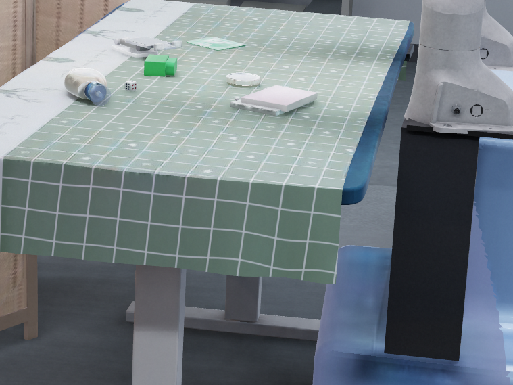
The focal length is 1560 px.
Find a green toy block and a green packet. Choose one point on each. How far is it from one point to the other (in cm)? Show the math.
Green toy block: pixel (156, 69), depth ≈ 304.0 cm
Green packet: pixel (203, 42), depth ≈ 335.8 cm
Difference across the image ≈ 9.5 cm
Depth difference = 335.8 − 304.0 = 31.8 cm
Straight-line distance = √(difference across the image² + depth difference²) = √(9.5² + 31.8²) = 33.2 cm
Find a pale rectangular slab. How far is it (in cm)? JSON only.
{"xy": [271, 103], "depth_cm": 282.6}
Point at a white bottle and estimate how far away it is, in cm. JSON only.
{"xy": [84, 82], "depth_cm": 280.8}
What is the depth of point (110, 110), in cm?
277.1
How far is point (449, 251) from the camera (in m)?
2.85
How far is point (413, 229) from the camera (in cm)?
284.2
